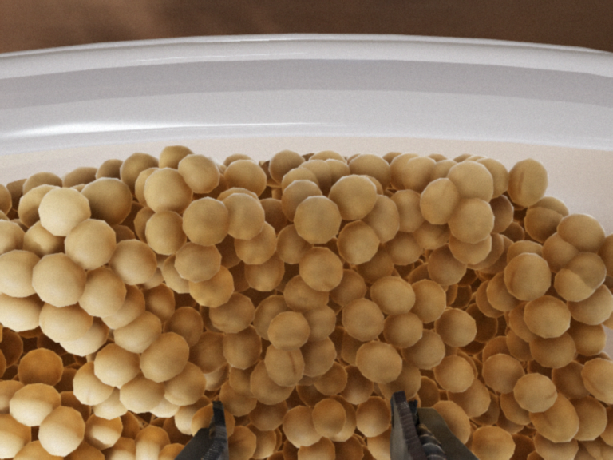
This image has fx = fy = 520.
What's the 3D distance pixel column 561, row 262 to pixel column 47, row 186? 7.9 cm
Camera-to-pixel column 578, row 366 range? 8.6 cm
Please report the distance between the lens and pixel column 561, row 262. 8.1 cm
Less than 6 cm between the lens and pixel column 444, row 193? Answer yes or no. No
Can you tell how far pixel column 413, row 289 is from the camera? 8.6 cm
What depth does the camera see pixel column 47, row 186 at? 7.8 cm
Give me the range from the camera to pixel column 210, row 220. 7.1 cm
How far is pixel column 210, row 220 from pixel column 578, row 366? 6.5 cm
